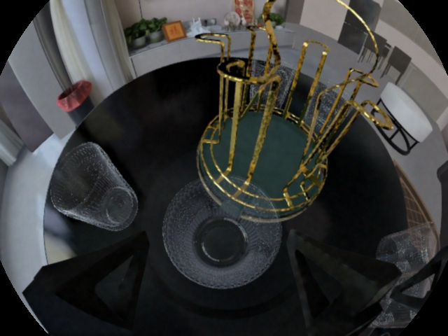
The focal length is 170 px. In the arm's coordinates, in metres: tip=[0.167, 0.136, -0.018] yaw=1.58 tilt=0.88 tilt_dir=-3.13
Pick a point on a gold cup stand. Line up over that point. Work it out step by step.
Gold cup stand: at (262, 154)
Going straight down, the gripper lands at: (218, 248)
Error right in the image: about 0.066 m
Error up in the image: about 0.134 m
Image right, in the arm's axes = (cos(yaw), sin(yaw)) = (cos(1.58), sin(1.58)) = (-0.009, 1.000)
Image up, in the arm's axes = (-sin(yaw), cos(yaw)) = (-1.000, -0.009)
Move = error right * image right + error up * image up = 0.066 * (-0.009, 1.000) + 0.134 * (-1.000, -0.009) = (-0.135, 0.065) m
New position = tip + move = (0.167, 0.136) + (-0.135, 0.065) = (0.032, 0.201) m
Length of the move = sqrt((-0.135)^2 + 0.065^2) = 0.150 m
Lined up already (within 0.02 m)? 0.150 >= 0.02, so no
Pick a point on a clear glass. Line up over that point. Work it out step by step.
Clear glass: at (114, 202)
Going straight down, the gripper lands at: (218, 248)
Error right in the image: about -0.106 m
Error up in the image: about 0.033 m
Image right, in the arm's axes = (cos(yaw), sin(yaw)) = (cos(1.58), sin(1.58)) = (-0.009, 1.000)
Image up, in the arm's axes = (-sin(yaw), cos(yaw)) = (-1.000, -0.009)
Move = error right * image right + error up * image up = -0.106 * (-0.009, 1.000) + 0.033 * (-1.000, -0.009) = (-0.032, -0.106) m
New position = tip + move = (0.167, 0.136) + (-0.032, -0.106) = (0.135, 0.030) m
Length of the move = sqrt((-0.032)^2 + (-0.106)^2) = 0.111 m
Lined up already (within 0.02 m)? 0.111 >= 0.02, so no
